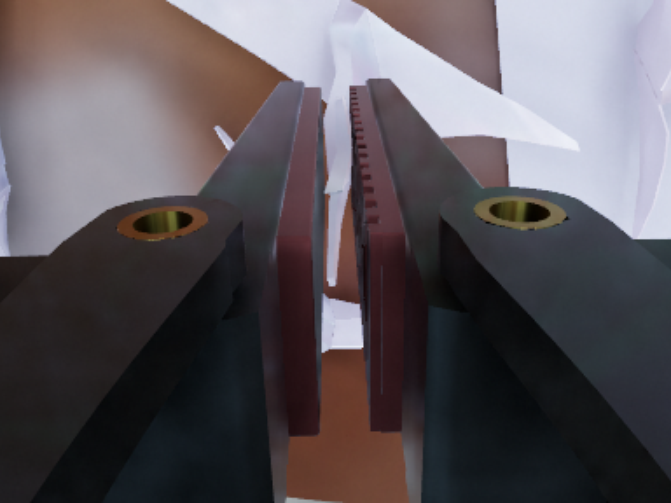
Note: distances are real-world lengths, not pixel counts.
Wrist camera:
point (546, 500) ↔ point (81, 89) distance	177 mm
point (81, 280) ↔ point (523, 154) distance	188 mm
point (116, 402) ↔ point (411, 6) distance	177 mm
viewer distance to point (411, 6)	186 mm
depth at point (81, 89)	188 mm
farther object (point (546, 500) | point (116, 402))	Point (546, 500)
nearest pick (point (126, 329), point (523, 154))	Point (126, 329)
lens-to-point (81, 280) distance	37 mm
